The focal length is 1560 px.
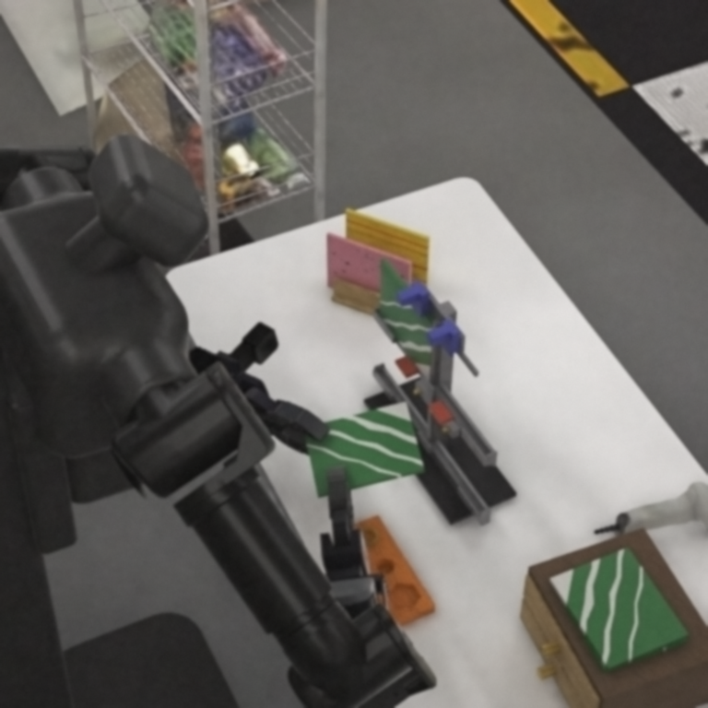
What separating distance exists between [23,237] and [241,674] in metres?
1.48

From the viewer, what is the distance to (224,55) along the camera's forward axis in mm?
3118

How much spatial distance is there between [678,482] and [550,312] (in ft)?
1.28

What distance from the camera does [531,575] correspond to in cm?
209.9

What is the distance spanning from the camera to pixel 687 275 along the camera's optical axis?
12.176 feet

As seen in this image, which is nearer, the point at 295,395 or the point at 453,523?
the point at 453,523

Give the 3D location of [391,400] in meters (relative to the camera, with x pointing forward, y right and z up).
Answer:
(2.425, 0.058, -0.072)

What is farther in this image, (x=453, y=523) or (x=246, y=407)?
(x=453, y=523)

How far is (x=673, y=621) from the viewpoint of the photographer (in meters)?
2.03

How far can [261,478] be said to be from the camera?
3.30 meters

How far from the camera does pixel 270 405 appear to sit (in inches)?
87.00

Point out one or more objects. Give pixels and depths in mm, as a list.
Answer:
- wire rack (206, 115): 3018 mm
- green striped slab (619, 638): 2009 mm

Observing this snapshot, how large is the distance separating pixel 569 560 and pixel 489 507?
0.628 ft

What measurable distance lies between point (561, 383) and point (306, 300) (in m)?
0.45

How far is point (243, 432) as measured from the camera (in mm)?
1581

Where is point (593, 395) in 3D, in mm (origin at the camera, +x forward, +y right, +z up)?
(2468, 378, -65)

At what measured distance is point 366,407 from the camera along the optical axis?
8.038ft

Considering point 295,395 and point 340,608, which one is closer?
point 340,608
